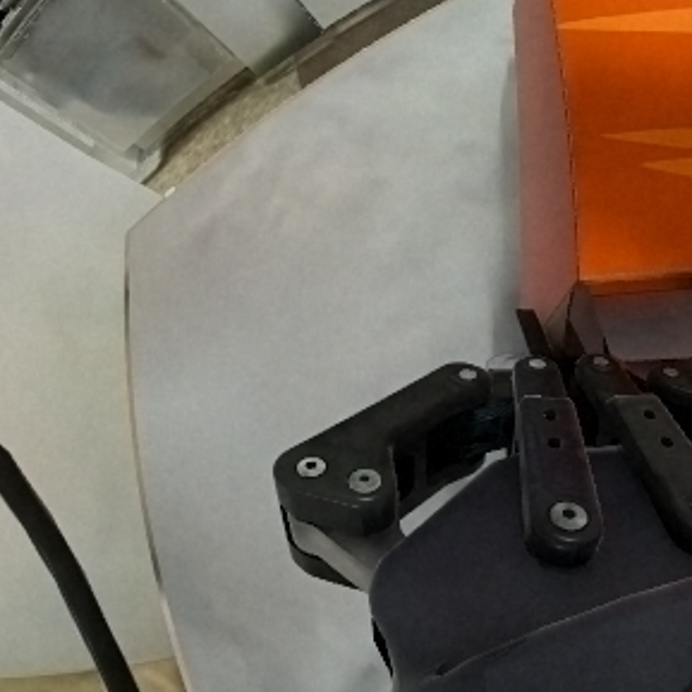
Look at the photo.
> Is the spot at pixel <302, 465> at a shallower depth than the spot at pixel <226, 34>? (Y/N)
Y.
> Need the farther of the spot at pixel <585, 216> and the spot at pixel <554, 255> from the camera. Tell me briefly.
The spot at pixel <554, 255>, by depth.
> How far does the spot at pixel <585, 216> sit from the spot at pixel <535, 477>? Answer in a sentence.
It comes to 6.7 cm.
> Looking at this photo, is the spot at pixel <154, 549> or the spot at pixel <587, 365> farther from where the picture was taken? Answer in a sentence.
The spot at pixel <154, 549> is the farther one.
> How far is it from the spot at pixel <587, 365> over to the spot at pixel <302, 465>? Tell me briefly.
Just about 7.4 cm.
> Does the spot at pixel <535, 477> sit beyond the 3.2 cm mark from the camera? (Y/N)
Y.
